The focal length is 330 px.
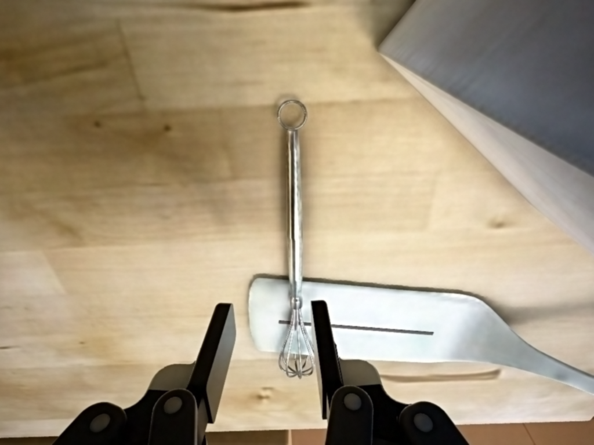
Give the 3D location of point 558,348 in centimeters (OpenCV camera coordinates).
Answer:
(17.2, 8.3, 22.0)

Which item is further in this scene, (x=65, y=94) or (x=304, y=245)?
(x=304, y=245)

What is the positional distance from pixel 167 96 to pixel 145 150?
0.027m

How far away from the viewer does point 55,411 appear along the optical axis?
0.860 feet

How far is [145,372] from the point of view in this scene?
235 millimetres

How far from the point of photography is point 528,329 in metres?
0.210

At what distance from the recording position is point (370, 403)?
95 millimetres

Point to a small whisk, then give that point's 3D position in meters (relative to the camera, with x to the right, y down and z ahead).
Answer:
(294, 283), at (-0.001, 0.032, 0.177)

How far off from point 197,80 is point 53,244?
0.120m

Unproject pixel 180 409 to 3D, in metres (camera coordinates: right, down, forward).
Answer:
(-0.033, 0.052, 0.094)

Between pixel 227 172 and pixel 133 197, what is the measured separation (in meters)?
0.048

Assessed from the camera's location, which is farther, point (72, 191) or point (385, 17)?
point (72, 191)

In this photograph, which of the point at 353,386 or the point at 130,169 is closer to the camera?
the point at 353,386

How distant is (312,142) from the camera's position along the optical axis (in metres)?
0.146

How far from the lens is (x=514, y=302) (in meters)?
0.197

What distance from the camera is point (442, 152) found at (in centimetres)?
14.8

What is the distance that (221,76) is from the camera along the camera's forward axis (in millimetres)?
132

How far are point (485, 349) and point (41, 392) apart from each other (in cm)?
31.3
